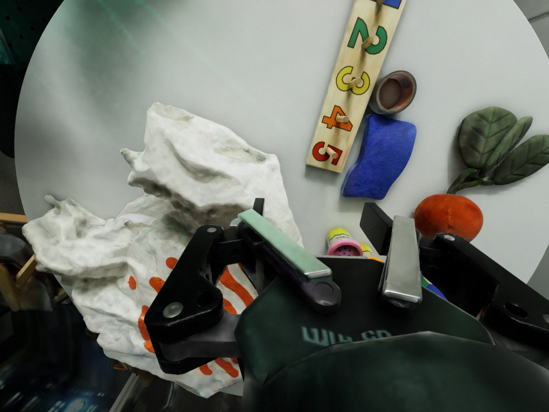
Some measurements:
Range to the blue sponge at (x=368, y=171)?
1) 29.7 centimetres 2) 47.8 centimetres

1

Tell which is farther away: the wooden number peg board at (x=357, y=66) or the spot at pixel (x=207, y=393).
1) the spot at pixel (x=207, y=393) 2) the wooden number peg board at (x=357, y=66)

1

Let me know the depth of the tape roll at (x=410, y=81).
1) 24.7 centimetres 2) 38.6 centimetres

1

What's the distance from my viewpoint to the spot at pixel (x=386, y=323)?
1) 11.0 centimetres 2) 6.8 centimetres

2

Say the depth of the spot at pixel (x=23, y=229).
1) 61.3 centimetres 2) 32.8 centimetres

2

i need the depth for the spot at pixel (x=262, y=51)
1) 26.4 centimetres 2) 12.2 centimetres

1

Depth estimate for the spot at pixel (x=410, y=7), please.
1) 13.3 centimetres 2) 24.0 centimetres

2

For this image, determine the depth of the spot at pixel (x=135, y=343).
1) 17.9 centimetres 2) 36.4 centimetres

2

